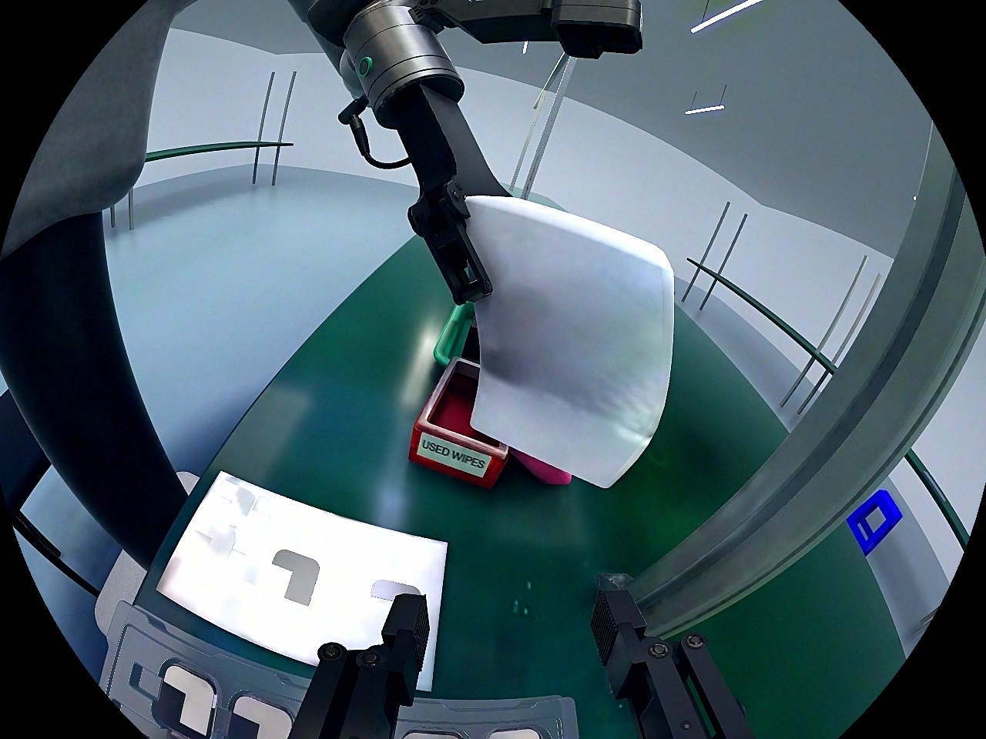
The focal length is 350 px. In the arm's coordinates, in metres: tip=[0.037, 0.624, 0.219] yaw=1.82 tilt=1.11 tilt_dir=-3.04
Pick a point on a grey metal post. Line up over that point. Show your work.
Grey metal post: pixel (692, 589)
Where the gripper would land: (437, 664)
Gap right in the image ≈ 0.116 m
Gap up in the image ≈ 0.019 m
Image right, in the arm's axes = (cos(yaw), sin(yaw)) = (cos(1.82), sin(1.82)) = (-0.247, 0.969)
Image up, in the arm's axes = (-sin(yaw), cos(yaw)) = (-0.969, -0.247)
Move = gap right × image right + gap up × image up = 0.116 × (-0.247, 0.969) + 0.019 × (-0.969, -0.247) = (-0.047, 0.108) m
Target = tip + move = (0.037, 0.624) + (-0.047, 0.108) = (-0.010, 0.732) m
Distance to move = √((-0.047)² + 0.108²) = 0.118 m
Lined up before moving (within 0.02 m)? 0.118 ≥ 0.02, so no
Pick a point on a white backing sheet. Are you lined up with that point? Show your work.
White backing sheet: pixel (215, 586)
Where the gripper would land: (437, 664)
Gap right in the image ≈ -0.150 m
Gap up in the image ≈ 0.009 m
Image right, in the arm's axes = (cos(yaw), sin(yaw)) = (cos(1.82), sin(1.82)) = (-0.247, 0.969)
Image up, in the arm's axes = (-sin(yaw), cos(yaw)) = (-0.969, -0.247)
Move = gap right × image right + gap up × image up = -0.150 × (-0.247, 0.969) + 0.009 × (-0.969, -0.247) = (0.028, -0.148) m
Target = tip + move = (0.037, 0.624) + (0.028, -0.148) = (0.065, 0.476) m
Distance to move = √(0.028² + (-0.148)²) = 0.151 m
Lined up (within 0.02 m)? 0.151 ≥ 0.02, so no
